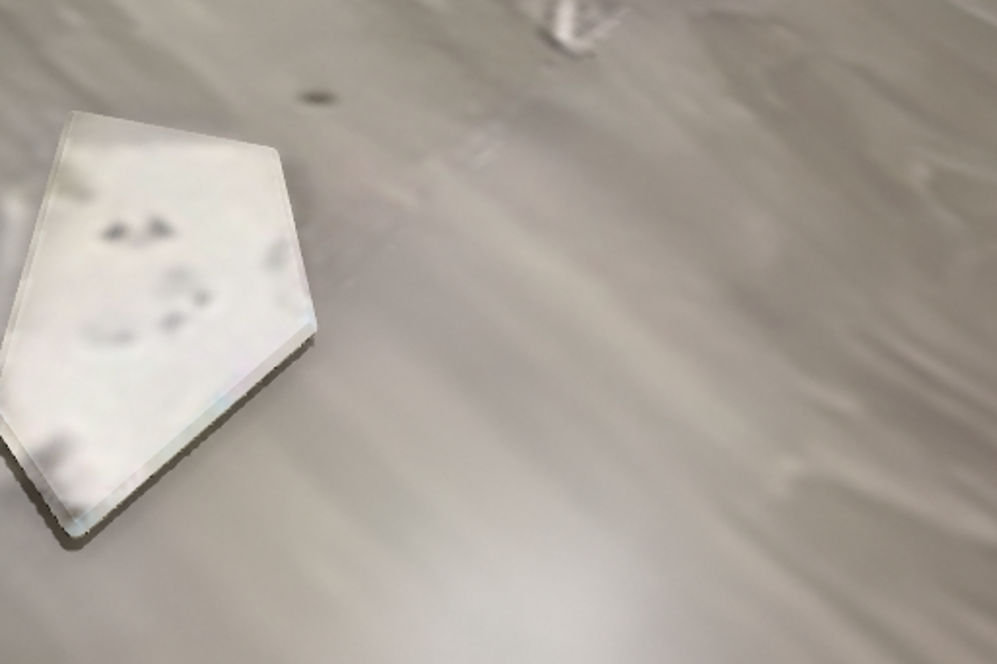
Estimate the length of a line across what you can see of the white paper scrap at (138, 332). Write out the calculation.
Physical size ≈ 3.6 cm
Opposite edges: (15, 298), (272, 370)
Size in the image = √((272 − 15)² + (370 − 298)²) = 267 px
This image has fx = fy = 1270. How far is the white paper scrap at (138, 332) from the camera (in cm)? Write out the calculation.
Depth = focal length × physical size / size in the image = 1270 × 3.6 / 267 = 17.1 cm
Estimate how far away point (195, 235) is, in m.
0.181
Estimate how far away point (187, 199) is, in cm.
18.5
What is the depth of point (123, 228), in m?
0.180
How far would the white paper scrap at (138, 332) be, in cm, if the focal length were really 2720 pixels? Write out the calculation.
Depth = focal length × physical size / size in the image = 2720 × 3.6 / 267 = 36.7 cm
